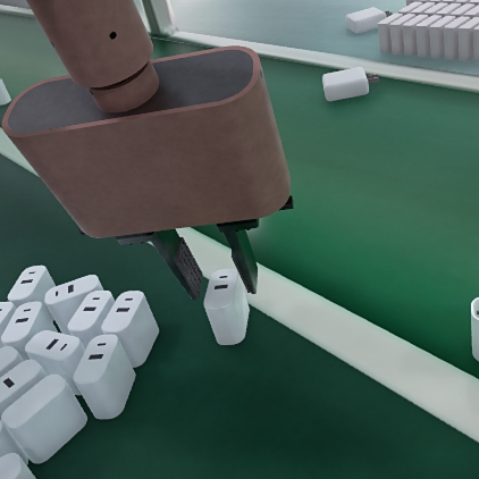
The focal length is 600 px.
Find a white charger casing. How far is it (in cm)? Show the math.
Position in the image: (229, 294)
Edge pixels: (215, 271), (237, 342)
Apparent size = √((237 − 215)² + (342 − 271)²) = 74 px
Physical size ≈ 6.0 cm
Depth = focal length × physical size / apparent size = 600 × 6.0 / 74 = 48.6 cm
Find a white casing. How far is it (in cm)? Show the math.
Position in the image: (98, 388)
Edge pixels: (88, 344), (122, 411)
Apparent size = √((122 − 88)² + (411 − 344)²) = 75 px
Physical size ≈ 5.6 cm
Depth = focal length × physical size / apparent size = 600 × 5.6 / 75 = 44.8 cm
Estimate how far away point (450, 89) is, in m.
0.79
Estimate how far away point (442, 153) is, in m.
0.66
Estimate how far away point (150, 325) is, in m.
0.50
